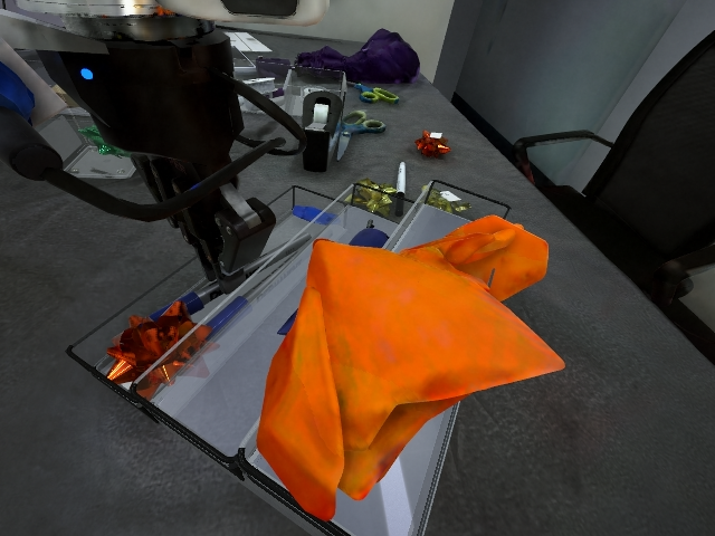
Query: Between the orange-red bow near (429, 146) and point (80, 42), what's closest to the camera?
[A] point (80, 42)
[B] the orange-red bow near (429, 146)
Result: [A]
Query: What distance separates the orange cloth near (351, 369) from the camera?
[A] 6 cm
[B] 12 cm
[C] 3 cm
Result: [B]
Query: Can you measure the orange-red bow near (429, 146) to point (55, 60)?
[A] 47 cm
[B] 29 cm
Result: [A]
